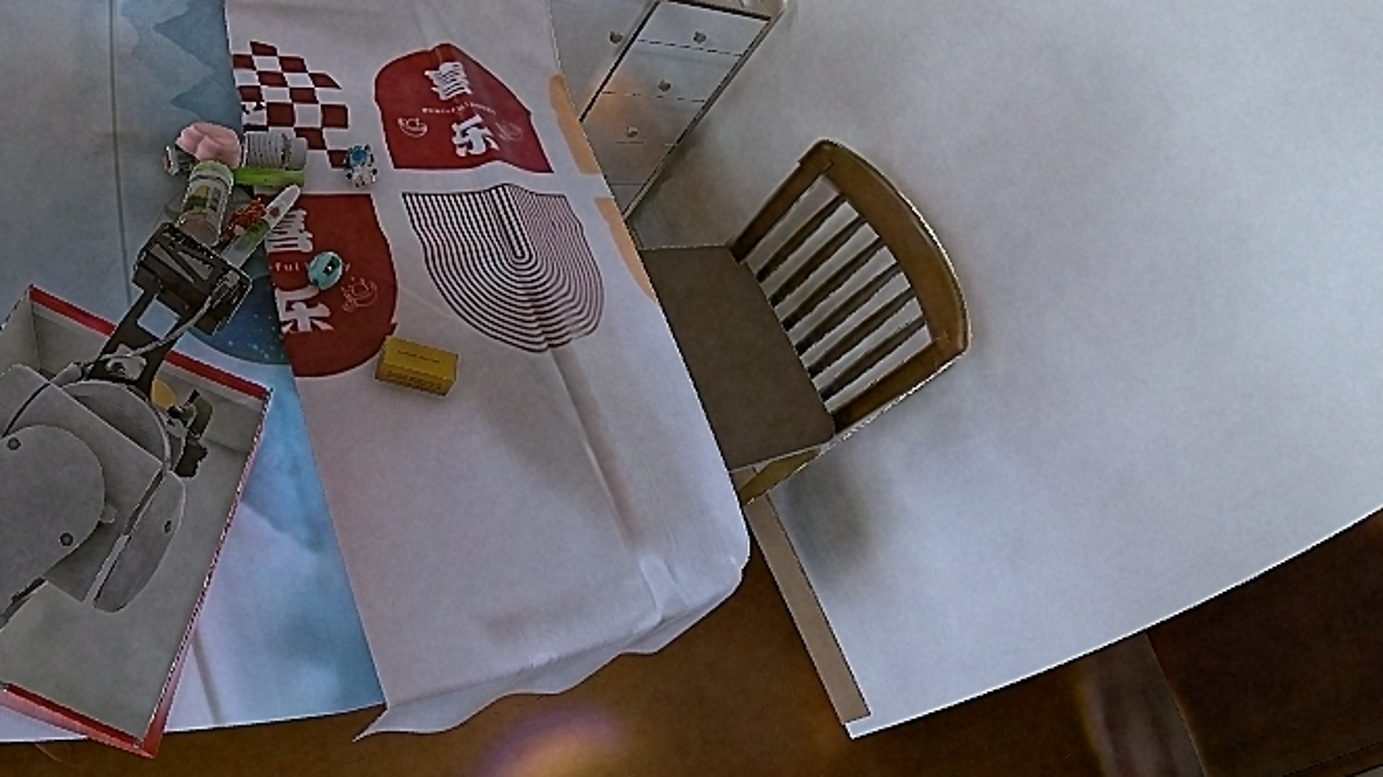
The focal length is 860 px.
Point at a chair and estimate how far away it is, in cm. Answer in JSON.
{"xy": [761, 400], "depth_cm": 144.6}
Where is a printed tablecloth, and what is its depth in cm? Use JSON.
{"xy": [563, 369], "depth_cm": 85.6}
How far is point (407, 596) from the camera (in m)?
0.67
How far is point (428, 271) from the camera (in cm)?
84.7
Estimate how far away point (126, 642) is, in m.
0.54
